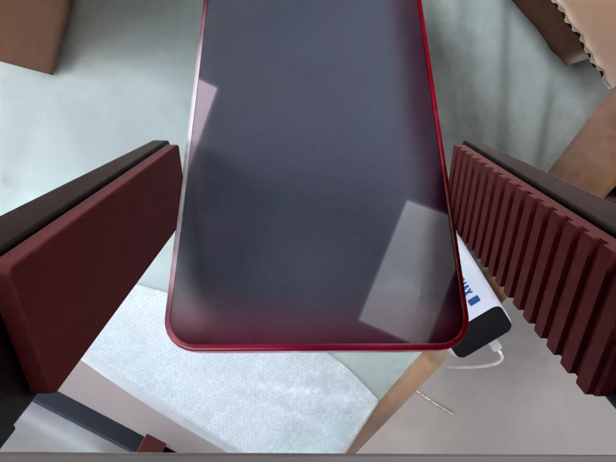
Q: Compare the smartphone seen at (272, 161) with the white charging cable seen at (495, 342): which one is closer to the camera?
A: The smartphone.
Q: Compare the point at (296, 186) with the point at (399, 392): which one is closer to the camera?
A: The point at (296, 186).
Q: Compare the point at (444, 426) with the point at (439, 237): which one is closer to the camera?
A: The point at (439, 237).
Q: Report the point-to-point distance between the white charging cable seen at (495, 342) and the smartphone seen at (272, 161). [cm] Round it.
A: 38 centimeters.
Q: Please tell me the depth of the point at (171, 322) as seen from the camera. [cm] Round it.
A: 10 centimeters.
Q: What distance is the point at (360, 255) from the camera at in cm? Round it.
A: 11 centimeters.
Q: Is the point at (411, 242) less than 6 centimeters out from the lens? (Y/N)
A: N.
